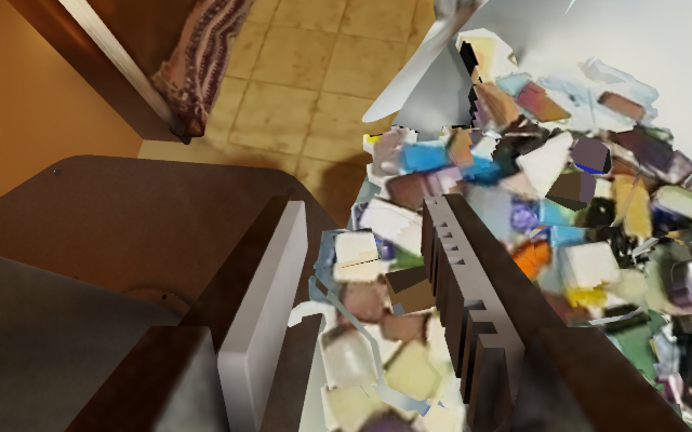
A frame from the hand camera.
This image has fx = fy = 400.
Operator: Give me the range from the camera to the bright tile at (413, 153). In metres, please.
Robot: The bright tile at (413, 153) sits about 0.124 metres away.
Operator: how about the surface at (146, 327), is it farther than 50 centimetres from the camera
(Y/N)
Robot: N
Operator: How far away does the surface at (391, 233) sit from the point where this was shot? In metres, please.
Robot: I'd estimate 0.116 metres.
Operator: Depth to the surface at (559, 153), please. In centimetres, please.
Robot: Its depth is about 12.1 centimetres.
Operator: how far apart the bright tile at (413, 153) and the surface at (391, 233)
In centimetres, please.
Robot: Estimated: 2.7 centimetres.
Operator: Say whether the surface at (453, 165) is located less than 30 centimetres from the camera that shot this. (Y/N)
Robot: Y
